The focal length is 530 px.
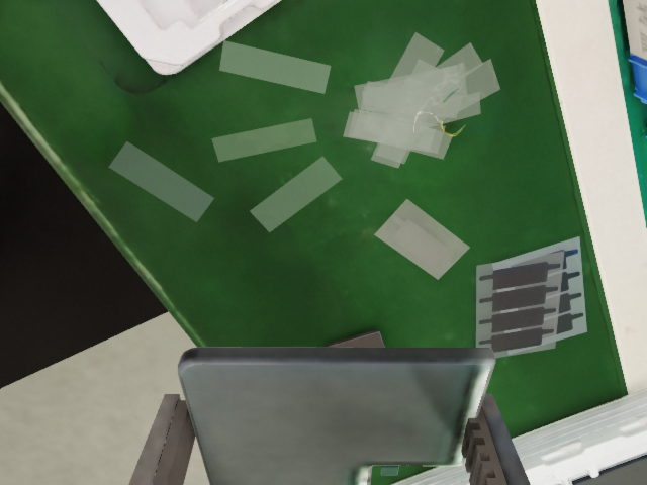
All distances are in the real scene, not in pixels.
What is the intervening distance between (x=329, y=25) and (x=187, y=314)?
222 mm

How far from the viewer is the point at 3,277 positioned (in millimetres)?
825

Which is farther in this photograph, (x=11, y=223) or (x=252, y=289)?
(x=11, y=223)

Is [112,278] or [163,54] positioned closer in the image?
[163,54]

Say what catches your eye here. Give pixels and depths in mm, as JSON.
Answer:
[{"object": "stacked plastic trays", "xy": [602, 407], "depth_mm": 481}, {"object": "clear film strip", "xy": [186, 202], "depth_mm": 344}]

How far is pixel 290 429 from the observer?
0.126m

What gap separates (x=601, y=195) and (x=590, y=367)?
0.167 meters

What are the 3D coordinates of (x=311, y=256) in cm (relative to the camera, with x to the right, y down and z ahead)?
(-0.8, 1.0, 37.6)

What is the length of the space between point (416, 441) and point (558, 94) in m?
0.279

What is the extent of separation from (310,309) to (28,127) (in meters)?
0.219

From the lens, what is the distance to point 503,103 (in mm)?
334

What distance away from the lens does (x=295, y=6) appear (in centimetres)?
29.5

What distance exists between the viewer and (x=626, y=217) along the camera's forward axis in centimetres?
38.5

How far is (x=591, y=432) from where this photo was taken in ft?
1.523

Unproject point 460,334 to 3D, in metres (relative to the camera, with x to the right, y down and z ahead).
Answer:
(0.109, 0.074, 0.426)

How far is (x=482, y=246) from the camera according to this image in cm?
38.6

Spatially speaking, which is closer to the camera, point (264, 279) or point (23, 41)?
point (23, 41)

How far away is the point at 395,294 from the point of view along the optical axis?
40.0 centimetres
